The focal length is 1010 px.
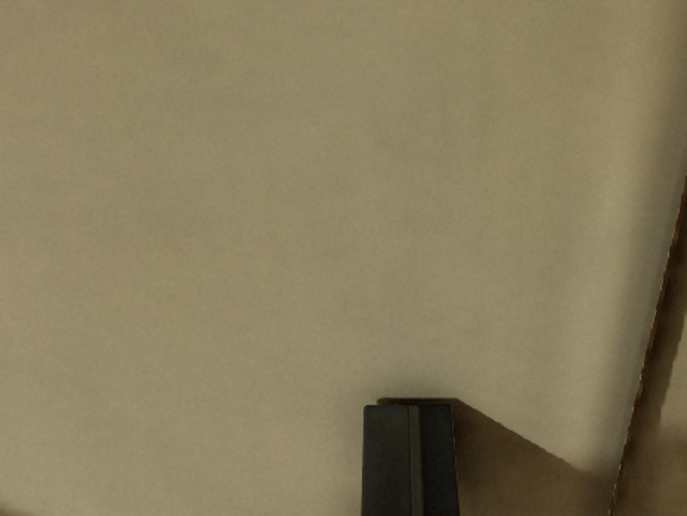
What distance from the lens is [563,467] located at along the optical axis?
0.453ft

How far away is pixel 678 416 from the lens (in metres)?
0.148

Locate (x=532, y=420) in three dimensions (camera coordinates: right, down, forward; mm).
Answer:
(25, 22, 133)

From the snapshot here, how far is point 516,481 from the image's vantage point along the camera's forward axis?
14.1 centimetres

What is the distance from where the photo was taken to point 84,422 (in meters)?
0.142

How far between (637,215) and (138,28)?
5.7 cm

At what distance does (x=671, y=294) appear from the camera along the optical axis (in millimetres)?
134

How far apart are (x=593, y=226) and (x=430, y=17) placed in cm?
3.1

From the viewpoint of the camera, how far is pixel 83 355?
13.4 cm

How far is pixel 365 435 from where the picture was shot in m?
0.126

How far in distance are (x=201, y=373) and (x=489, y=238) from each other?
1.71 inches

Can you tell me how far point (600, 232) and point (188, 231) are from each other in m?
0.048

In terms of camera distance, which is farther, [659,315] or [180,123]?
[659,315]

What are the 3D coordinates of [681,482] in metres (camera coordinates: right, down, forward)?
(0.054, 0.036, 0.157)

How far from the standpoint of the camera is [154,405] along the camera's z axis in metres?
0.138

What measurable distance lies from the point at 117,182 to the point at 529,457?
2.61 inches

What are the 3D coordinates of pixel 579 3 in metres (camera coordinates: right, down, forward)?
(0.023, -0.025, 0.098)

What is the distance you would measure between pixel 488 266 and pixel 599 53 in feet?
0.095

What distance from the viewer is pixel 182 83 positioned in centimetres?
10.8
